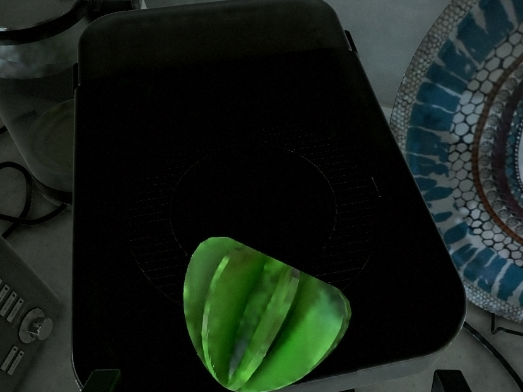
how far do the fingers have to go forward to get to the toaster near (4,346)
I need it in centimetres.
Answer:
28.1cm.
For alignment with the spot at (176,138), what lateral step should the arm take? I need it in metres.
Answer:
Left: 0.056m.
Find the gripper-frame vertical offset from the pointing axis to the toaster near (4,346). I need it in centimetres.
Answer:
Down: 18.5cm.
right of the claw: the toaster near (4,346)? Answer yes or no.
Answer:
No.
